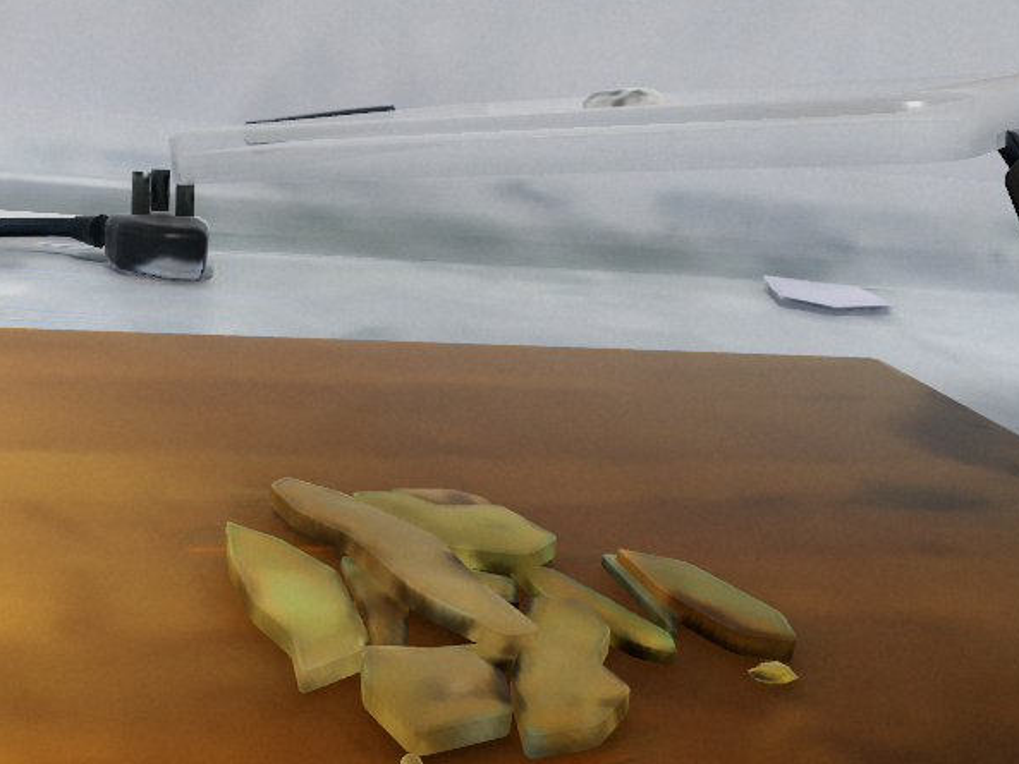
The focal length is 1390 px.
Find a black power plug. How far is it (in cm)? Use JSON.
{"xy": [129, 251], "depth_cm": 48.5}
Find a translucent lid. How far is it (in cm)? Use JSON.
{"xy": [671, 124], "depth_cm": 24.0}
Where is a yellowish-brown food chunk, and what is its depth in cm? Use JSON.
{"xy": [579, 696], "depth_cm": 17.1}
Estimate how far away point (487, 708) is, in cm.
16.5
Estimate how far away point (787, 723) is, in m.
0.178
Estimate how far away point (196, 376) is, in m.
0.298
